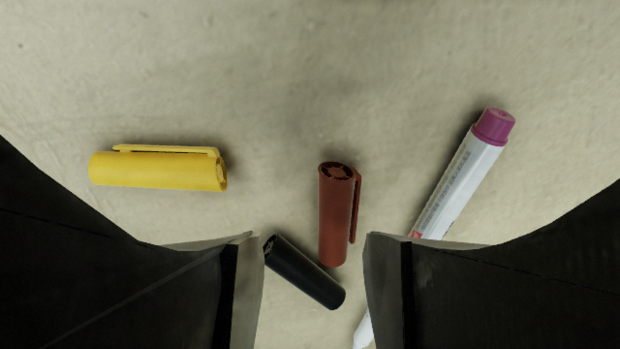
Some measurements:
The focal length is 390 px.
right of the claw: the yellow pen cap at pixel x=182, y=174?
No
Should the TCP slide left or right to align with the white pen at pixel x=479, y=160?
Right
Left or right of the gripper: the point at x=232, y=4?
Left
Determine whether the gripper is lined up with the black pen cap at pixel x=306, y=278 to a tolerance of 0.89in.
No
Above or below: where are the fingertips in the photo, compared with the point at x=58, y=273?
Above
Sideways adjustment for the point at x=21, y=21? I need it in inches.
Left: 3in
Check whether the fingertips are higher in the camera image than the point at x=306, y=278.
Yes
